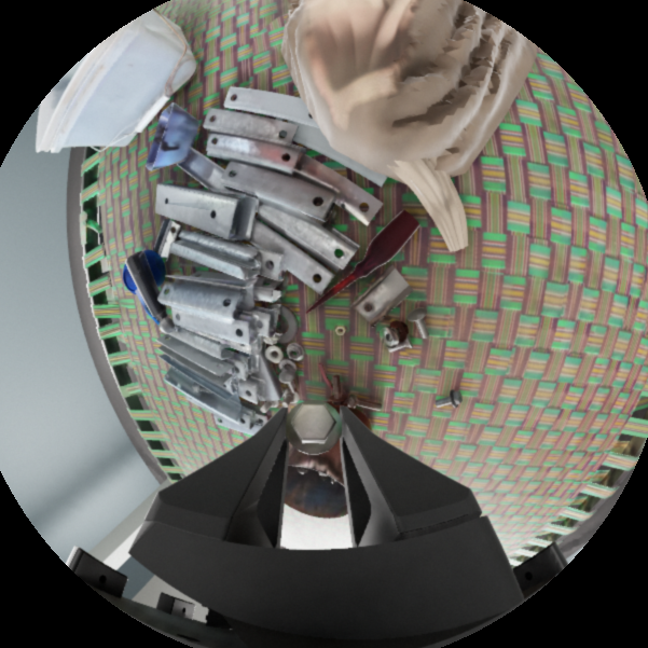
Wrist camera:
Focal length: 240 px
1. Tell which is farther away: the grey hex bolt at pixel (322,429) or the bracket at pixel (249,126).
the bracket
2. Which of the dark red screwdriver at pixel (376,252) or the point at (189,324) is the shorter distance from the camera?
the dark red screwdriver at pixel (376,252)
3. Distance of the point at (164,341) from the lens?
330 millimeters
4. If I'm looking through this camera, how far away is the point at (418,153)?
116 millimeters
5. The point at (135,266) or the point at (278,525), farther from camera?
the point at (135,266)
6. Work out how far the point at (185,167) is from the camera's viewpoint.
256 millimeters
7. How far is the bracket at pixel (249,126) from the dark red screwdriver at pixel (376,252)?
221 millimeters
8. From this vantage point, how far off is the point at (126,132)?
218 millimeters
